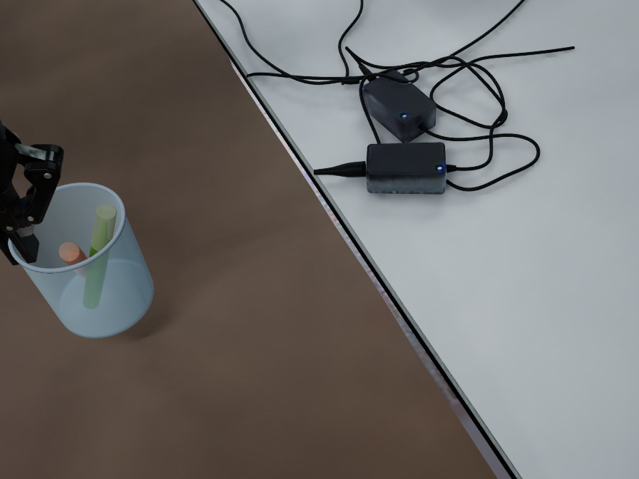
[request] What's the length of the vector from the black power adapter @ <409, 104> to the point at <578, 452>?
[reply] Approximately 40.5 cm
[request] Judge whether the orange felt pen @ <67, 251> lies more than 36 cm away from the camera. Answer yes or no.
[reply] Yes
[request] how far away is the black power adapter @ <409, 104> from the camera in this shot
[reply] Approximately 80.7 cm
[request] So how far away from us is the point at <578, 452> in this picture?
[reply] Approximately 56.5 cm
